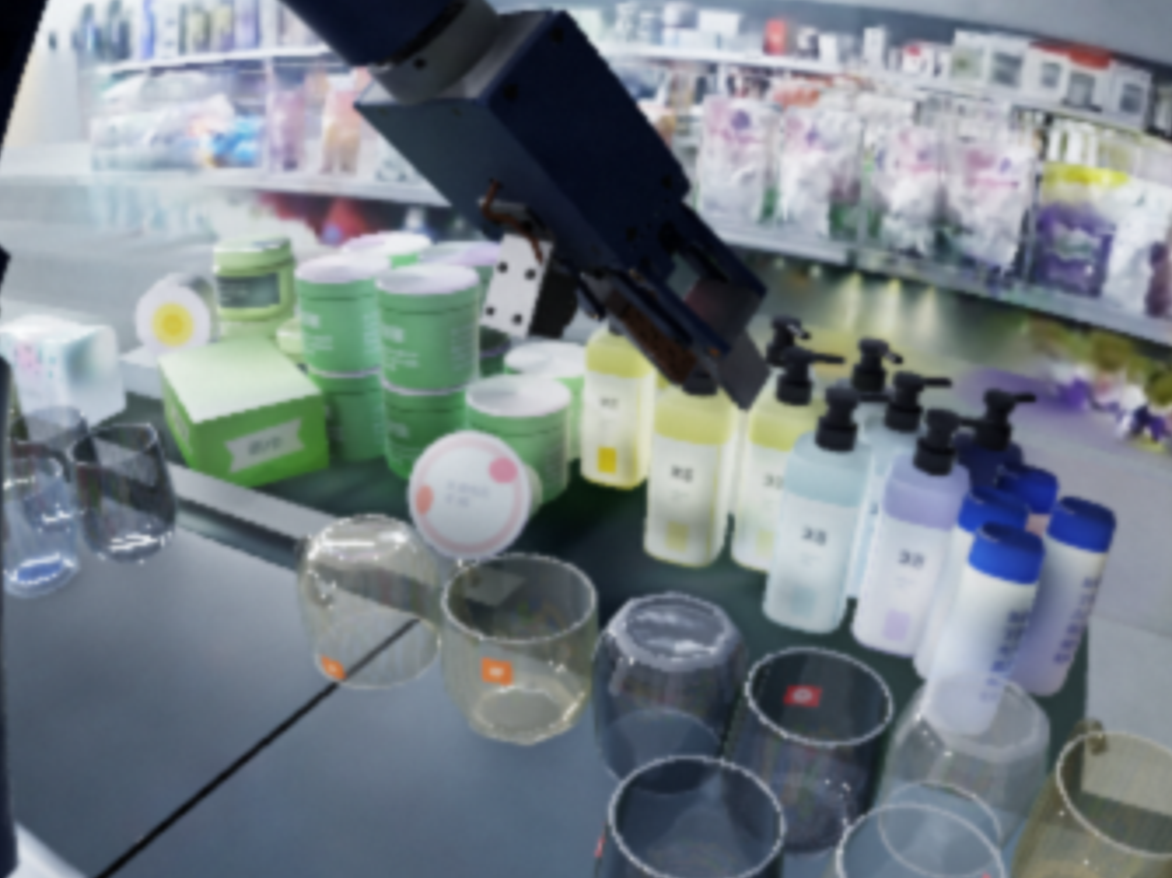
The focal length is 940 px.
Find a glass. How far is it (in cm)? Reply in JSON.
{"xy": [512, 648], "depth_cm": 48.6}
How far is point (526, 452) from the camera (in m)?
0.808
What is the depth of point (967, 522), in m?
0.585
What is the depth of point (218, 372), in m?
0.890
